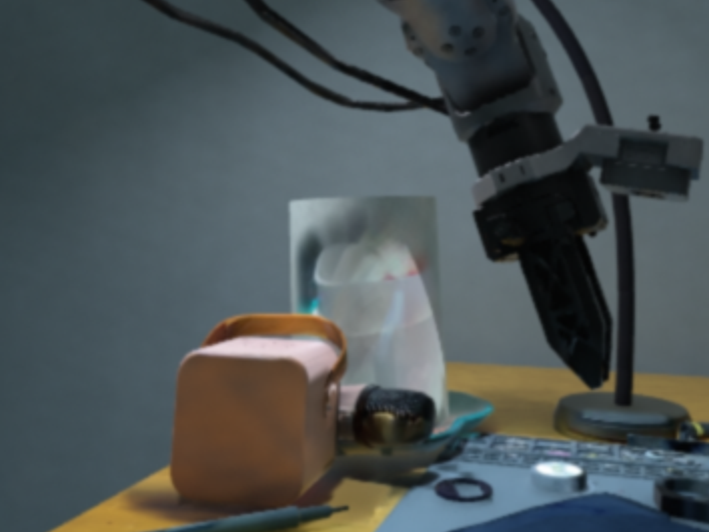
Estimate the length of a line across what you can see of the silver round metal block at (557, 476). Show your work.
Actual size ≈ 3.3 cm
Edge pixels: (530, 476), (586, 476)
Size in pixels = 586 - 530 = 56 px
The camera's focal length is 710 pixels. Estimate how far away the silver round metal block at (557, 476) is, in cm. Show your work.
Distance from the camera = focal length · actual size / size in pixels = 710 · 3.3 / 56 = 41.8 cm
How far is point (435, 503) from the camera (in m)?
0.403
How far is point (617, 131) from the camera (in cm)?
34.4
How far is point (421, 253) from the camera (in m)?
0.531
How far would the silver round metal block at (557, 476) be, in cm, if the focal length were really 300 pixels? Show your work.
Distance from the camera = focal length · actual size / size in pixels = 300 · 3.3 / 56 = 17.7 cm
